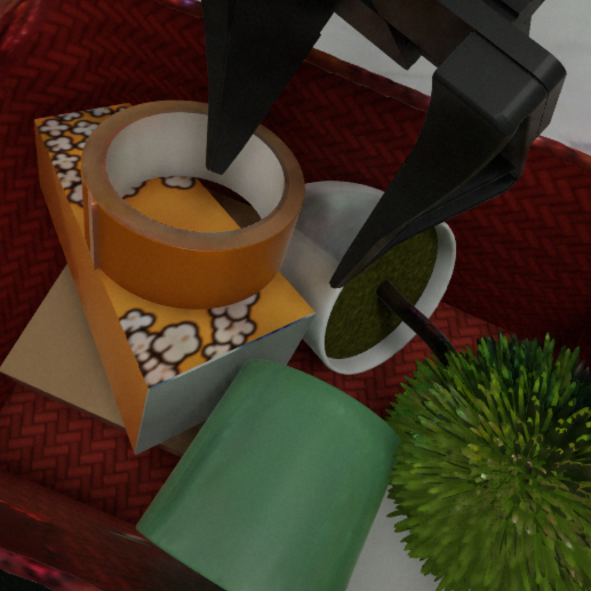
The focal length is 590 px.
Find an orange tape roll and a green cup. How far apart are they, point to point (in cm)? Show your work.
Orange tape roll: pixel (264, 166), depth ≈ 28.1 cm
Green cup: pixel (300, 495), depth ≈ 20.4 cm
Gap in the image plane ≈ 13.2 cm
Depth gap = 28.1 - 20.4 = 7.7 cm
Straight-line distance = sqrt(gap in the image plane^2 + depth gap^2) = sqrt(13.2^2 + 7.7^2) = 15.3 cm
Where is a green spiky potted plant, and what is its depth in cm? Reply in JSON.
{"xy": [513, 461], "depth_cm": 20.2}
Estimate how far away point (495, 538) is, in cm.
20.6
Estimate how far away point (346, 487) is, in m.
0.212
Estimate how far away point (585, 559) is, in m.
0.203
